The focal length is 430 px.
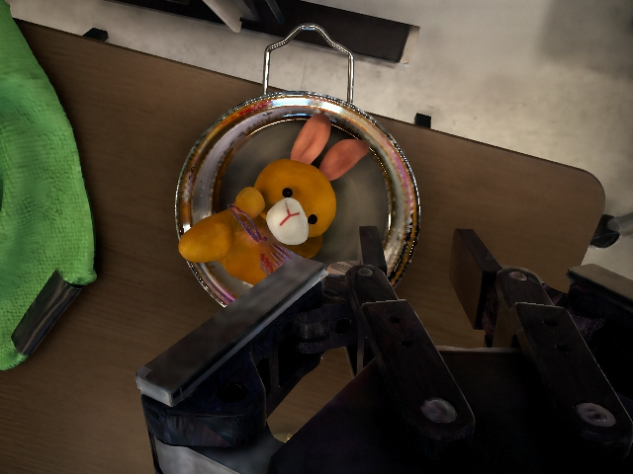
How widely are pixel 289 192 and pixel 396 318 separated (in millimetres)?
84

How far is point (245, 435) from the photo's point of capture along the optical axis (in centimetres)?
7.9

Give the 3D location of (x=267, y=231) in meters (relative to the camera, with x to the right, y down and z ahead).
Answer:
(-0.020, -0.002, 0.174)

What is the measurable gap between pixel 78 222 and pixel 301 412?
148mm

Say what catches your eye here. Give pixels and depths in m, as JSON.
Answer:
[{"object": "orange plush toy", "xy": [249, 255], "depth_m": 0.174}]

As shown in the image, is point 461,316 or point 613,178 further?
point 613,178

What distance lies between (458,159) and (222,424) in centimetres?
15.7

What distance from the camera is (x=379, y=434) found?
7.6 centimetres

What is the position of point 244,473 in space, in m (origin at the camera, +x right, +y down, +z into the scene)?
(-0.013, 0.041, 0.076)

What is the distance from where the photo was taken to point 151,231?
0.211 metres

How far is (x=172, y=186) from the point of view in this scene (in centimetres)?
20.5

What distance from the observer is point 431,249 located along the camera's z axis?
20.4 centimetres

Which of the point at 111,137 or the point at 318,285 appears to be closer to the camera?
the point at 318,285

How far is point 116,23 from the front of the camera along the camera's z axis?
0.859 metres

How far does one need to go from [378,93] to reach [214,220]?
2.515ft

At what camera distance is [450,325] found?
0.213 m

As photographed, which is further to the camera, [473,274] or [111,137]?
[111,137]

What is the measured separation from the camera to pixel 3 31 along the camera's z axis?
0.601 ft
